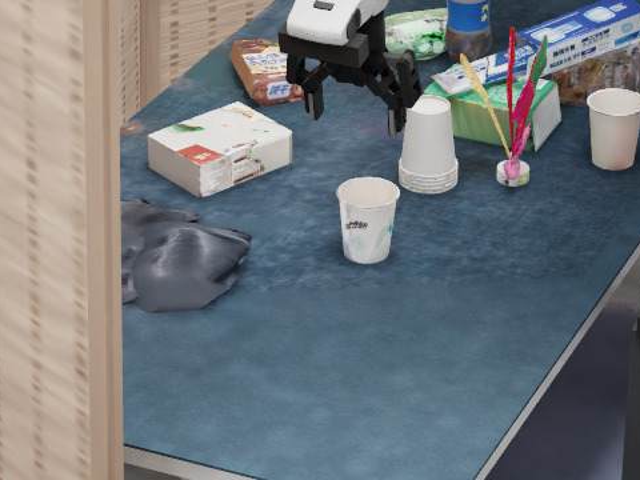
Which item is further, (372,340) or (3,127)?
(372,340)

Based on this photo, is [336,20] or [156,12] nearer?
[336,20]

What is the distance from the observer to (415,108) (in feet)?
11.825

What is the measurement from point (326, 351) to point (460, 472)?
27.7 centimetres

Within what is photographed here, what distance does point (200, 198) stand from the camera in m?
3.607

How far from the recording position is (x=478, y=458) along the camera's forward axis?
3.121m

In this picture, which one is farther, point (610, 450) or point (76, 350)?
point (610, 450)

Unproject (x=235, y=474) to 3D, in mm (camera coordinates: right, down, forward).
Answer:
(-89, 245, 3099)

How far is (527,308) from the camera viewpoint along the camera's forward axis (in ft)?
11.113

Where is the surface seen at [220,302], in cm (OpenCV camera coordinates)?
(-11.4, 7.1, 339.7)

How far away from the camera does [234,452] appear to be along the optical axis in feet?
10.261

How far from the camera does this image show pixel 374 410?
3201mm

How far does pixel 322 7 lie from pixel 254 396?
46.0 cm

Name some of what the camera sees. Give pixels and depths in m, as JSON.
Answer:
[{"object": "colourful decoration", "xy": [514, 171], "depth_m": 3.612}, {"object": "dark grey cloth", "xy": [198, 260], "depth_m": 3.425}, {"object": "white paper cup", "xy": [364, 234], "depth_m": 3.450}]

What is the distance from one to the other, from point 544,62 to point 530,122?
0.090 m

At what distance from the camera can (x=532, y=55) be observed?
376.2 centimetres

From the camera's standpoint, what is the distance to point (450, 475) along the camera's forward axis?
3093 mm

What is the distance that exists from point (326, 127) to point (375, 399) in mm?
642
